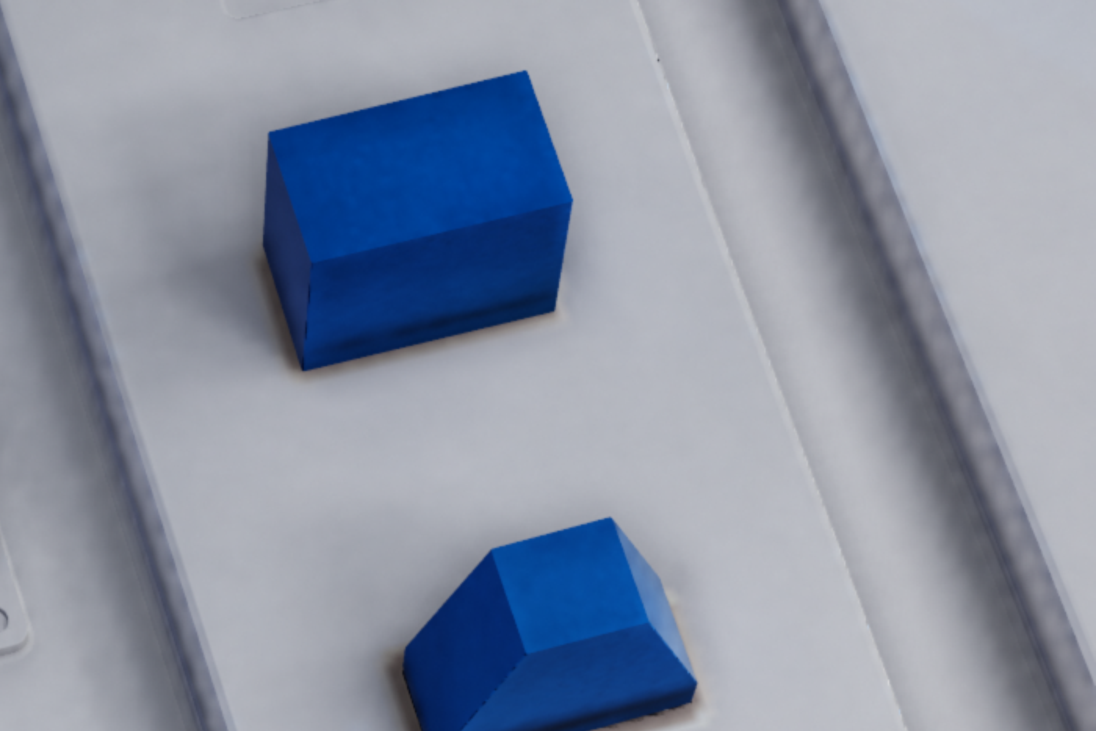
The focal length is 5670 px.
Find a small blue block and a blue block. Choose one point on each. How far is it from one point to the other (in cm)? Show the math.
Small blue block: pixel (591, 656), depth ≈ 41.6 cm
Blue block: pixel (454, 230), depth ≈ 43.0 cm
Difference in the image plane ≈ 3.2 cm
Depth difference = 43.0 - 41.6 = 1.4 cm
Total distance = sqrt(difference in the image plane^2 + depth difference^2) = sqrt(3.2^2 + 1.4^2) = 3.5 cm
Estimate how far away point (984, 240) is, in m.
0.450
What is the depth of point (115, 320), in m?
0.445
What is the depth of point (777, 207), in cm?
46.2
